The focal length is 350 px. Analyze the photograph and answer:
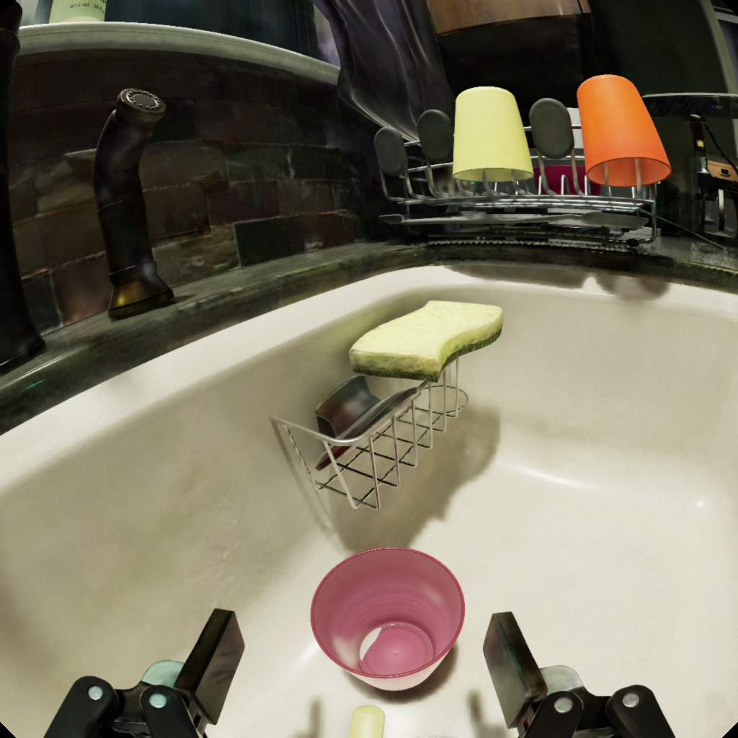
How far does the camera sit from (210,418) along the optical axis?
0.171m

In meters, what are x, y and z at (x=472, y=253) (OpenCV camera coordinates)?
(0.101, -0.113, 0.322)

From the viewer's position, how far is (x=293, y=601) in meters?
0.207

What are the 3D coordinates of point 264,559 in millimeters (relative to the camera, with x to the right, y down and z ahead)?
(-68, 125, 201)

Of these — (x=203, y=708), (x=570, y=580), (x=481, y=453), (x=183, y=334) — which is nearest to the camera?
(x=203, y=708)

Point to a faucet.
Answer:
(126, 248)

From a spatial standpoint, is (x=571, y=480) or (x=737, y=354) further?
(x=571, y=480)

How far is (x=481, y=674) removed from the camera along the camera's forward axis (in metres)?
0.158

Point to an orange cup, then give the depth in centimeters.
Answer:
(605,127), 17.5 centimeters

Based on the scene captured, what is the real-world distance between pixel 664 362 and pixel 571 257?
125 millimetres

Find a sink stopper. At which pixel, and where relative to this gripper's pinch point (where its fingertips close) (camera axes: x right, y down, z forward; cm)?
(358, 408), offset (-0.4, -6.5, 10.7)

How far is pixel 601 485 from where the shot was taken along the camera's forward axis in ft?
0.897

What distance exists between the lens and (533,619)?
18.6cm

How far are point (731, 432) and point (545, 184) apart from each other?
292 millimetres

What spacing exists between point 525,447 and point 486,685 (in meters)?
0.231

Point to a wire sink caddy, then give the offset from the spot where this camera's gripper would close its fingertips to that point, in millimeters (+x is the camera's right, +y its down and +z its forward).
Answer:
(413,407), offset (30, -66, 106)

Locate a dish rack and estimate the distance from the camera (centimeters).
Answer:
(437,150), 30.8 centimeters

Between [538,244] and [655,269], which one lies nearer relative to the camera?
[655,269]

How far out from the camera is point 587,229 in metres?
0.613

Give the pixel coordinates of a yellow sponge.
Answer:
(428, 327)

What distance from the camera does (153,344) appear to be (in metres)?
0.160

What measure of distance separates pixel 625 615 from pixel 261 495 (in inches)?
10.74

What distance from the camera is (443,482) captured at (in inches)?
12.93
